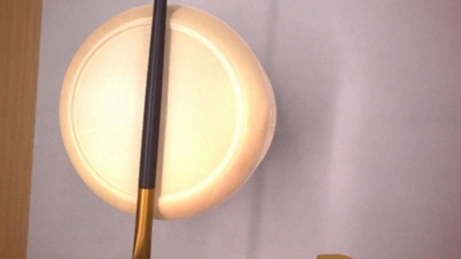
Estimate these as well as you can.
closer to gripper tips (the black brush @ (148, 152), the surface at (297, 69)) ... black brush @ (148, 152)
the surface at (109, 0) ahead of fingertips along the tool axis (centimetres) ... 23
the surface at (109, 0) side relative to gripper (left/right) ... left
gripper line to the surface at (109, 0), vertical (wrist cam) (centimetres; positive means down) ... -2
fingertip-to-surface at (403, 230) lateral offset (centimetres; positive means left) ... -11
